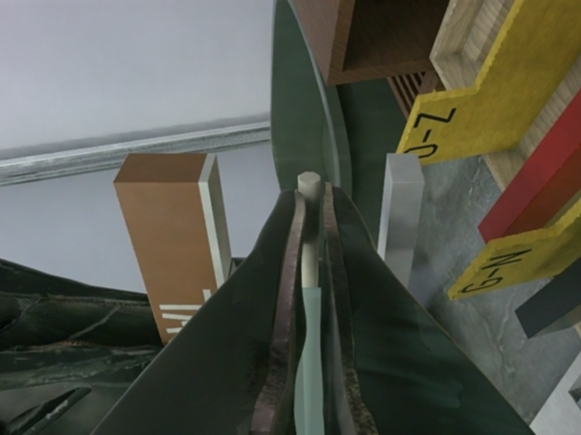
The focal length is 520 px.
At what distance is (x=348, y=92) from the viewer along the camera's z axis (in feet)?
1.422

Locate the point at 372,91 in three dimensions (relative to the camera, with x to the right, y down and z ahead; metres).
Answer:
(0.070, -0.109, 0.439)

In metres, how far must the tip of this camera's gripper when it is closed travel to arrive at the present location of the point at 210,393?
0.067

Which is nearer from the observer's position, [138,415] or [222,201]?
[138,415]

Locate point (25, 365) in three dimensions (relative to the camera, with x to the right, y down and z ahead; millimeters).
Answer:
(-73, 41, 144)

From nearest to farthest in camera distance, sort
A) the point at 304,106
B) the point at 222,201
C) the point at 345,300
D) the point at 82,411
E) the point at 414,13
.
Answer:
the point at 345,300 < the point at 222,201 < the point at 82,411 < the point at 414,13 < the point at 304,106

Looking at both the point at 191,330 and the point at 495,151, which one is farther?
the point at 495,151

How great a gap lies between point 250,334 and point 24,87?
2.398 feet

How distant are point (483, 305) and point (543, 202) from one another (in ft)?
0.745

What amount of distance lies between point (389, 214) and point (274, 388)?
0.058m

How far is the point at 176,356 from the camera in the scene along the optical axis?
7.4 centimetres

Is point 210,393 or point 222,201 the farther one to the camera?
point 222,201

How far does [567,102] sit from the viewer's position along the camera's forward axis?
21.0cm

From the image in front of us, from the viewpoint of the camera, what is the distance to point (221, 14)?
65.6 cm

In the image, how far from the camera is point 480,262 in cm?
17.7

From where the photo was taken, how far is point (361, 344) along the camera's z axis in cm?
7.5

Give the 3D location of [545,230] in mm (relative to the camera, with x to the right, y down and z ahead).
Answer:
(87, 4, 172)

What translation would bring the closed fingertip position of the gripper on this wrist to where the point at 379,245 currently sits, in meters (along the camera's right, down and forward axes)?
(0.018, 0.001, 0.006)

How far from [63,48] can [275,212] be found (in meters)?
0.643

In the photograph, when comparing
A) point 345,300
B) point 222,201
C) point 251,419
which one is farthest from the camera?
point 222,201

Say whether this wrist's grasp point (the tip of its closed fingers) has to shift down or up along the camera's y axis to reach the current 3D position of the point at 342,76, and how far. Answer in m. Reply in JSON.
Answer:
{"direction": "up", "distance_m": 0.083}

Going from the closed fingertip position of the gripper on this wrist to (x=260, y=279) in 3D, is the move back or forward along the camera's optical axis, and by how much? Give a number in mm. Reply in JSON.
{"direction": "back", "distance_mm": 40}

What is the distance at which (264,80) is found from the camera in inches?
31.11

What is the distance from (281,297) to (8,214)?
32.05 inches

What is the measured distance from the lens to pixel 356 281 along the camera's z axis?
88 mm

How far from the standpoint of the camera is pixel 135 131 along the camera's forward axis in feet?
2.729

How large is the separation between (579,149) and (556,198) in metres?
0.033
